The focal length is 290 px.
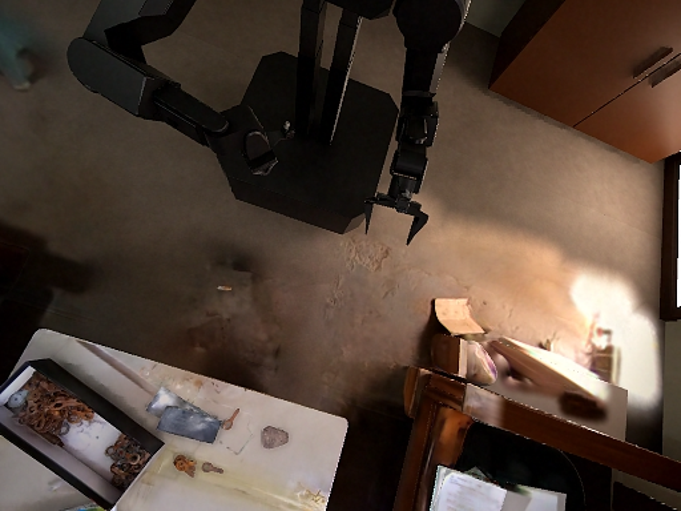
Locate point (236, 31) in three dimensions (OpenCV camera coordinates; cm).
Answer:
(-53.1, -114.0, 149.8)

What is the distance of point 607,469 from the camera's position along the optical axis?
3.366 ft

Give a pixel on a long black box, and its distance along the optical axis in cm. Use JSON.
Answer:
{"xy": [72, 467], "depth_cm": 62.9}

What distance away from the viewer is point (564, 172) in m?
1.678

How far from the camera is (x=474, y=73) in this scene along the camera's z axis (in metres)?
1.721

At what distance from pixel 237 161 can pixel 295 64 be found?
504mm

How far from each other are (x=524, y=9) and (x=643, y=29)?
58.2cm

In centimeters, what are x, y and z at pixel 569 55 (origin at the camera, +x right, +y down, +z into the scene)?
(106.8, -93.2, 137.0)

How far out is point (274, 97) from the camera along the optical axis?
3.819ft

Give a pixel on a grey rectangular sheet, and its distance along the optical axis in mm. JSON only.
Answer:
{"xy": [161, 401], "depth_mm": 711}

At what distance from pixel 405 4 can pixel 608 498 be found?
1572 millimetres

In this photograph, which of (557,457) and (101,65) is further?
(557,457)

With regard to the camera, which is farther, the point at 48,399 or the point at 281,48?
the point at 281,48

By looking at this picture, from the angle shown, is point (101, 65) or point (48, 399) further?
point (48, 399)

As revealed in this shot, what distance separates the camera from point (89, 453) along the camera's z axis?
66.1cm

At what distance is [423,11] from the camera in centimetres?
50.6

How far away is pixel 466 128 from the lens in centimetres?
162.2

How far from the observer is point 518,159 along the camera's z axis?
64.55 inches

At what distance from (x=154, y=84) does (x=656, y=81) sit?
201.5 centimetres
